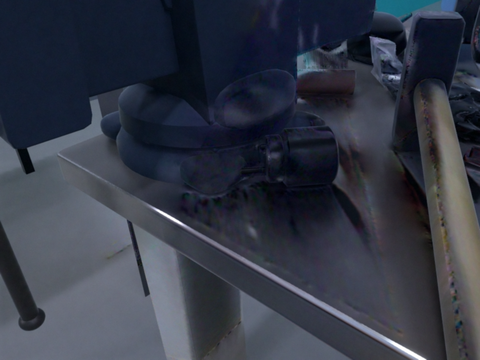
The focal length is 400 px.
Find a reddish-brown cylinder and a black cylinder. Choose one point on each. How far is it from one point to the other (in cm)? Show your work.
Reddish-brown cylinder: pixel (325, 80), depth ≈ 53.3 cm
Black cylinder: pixel (309, 161), depth ≈ 32.6 cm
Offset in the image plane ≈ 13.0 cm
Depth offset = 53.3 - 32.6 = 20.7 cm
Distance = √(offset in the image plane² + depth offset²) = √(13.0² + 20.7²) = 24.4 cm
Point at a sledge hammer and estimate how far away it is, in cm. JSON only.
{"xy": [433, 120], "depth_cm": 31.5}
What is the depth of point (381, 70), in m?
0.579
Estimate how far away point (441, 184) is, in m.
0.266
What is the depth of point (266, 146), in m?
0.333
